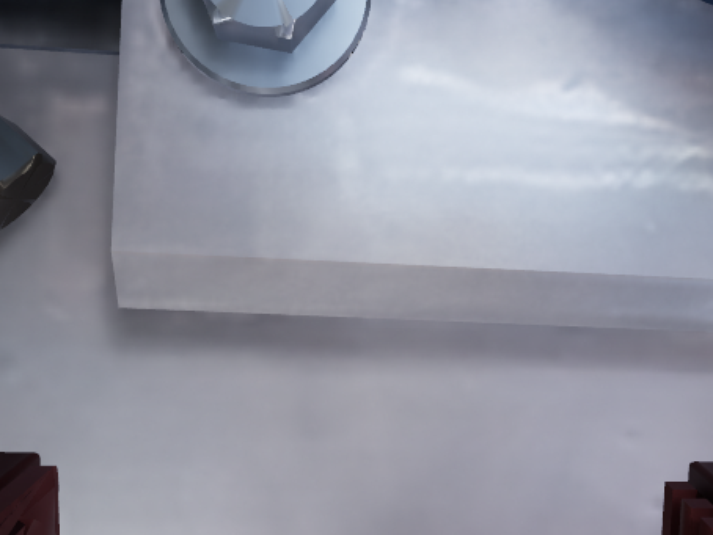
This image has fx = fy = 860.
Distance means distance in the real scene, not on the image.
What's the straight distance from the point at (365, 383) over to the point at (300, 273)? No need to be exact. about 3 cm
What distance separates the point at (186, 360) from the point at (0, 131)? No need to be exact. about 5 cm
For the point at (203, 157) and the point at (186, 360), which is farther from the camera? the point at (186, 360)
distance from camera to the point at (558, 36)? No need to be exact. about 14 cm
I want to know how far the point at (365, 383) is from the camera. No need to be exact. about 16 cm
